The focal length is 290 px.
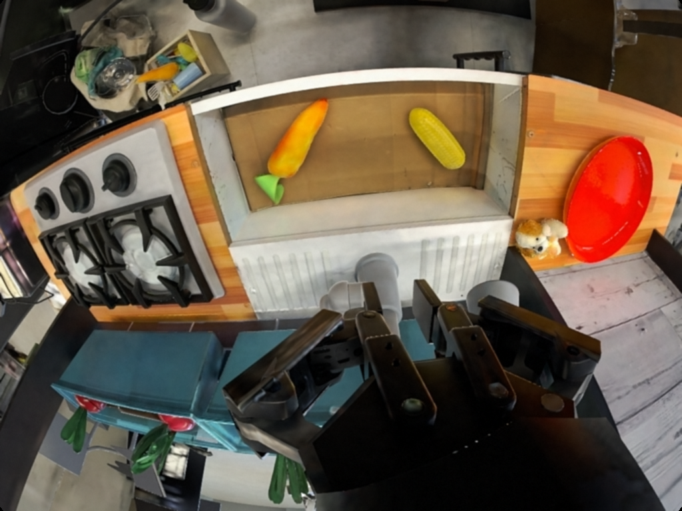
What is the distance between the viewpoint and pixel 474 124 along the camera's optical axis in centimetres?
31.6

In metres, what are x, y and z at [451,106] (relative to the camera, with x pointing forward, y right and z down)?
(0.304, 0.133, -0.180)

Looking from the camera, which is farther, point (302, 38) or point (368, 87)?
point (302, 38)

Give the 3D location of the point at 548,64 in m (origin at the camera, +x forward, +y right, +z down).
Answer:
(0.534, 0.567, -0.522)

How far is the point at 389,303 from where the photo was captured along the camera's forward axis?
10.20 inches

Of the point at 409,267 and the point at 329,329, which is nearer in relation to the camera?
the point at 329,329

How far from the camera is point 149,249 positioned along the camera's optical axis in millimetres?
279

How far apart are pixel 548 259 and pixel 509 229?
9.5 centimetres

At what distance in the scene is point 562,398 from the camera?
64mm

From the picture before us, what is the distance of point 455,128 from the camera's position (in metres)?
0.320

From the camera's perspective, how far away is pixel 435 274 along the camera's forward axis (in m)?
0.335

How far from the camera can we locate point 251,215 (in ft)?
1.226

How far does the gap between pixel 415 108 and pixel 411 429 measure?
0.323 meters

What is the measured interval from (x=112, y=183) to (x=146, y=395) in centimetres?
22.2

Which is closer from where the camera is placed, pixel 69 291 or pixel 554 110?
pixel 554 110

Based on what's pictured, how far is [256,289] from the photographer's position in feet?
1.133

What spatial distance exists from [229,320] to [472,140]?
1.327 ft
